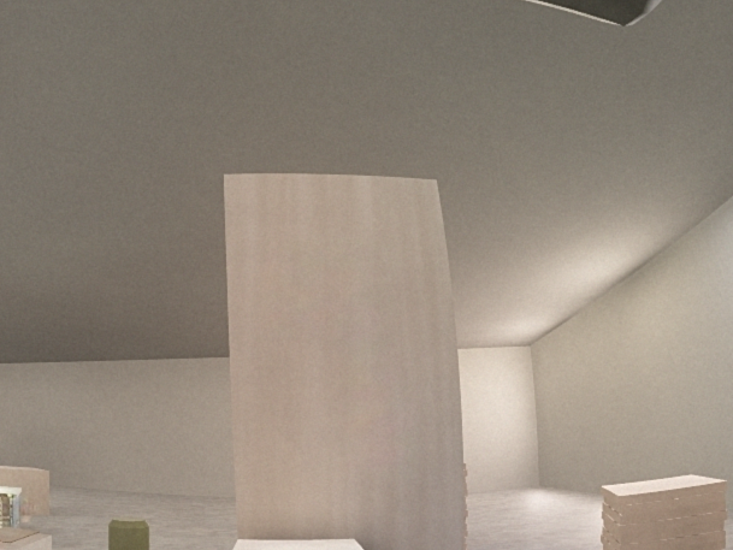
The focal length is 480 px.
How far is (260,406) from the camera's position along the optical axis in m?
0.084

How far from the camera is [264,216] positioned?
0.321 feet

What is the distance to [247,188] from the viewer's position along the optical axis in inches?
3.92

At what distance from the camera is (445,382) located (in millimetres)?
92

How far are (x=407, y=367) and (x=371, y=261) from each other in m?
0.022

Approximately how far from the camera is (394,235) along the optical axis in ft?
0.331

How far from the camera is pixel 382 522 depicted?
0.080m

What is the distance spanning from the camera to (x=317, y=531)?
7.7 centimetres

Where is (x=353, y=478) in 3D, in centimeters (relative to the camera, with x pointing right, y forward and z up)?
(-0.2, 8.2, -3.7)

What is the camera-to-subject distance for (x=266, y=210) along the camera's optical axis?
0.098m

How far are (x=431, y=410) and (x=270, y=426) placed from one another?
31mm

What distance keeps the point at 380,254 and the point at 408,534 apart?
55mm

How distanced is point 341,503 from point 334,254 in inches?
1.89

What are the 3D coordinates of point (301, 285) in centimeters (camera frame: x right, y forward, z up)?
(-1.3, 9.4, -0.2)

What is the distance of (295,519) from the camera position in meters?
0.078

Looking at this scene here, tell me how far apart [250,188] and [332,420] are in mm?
51

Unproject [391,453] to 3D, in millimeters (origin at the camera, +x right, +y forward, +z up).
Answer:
(5, 85, -32)
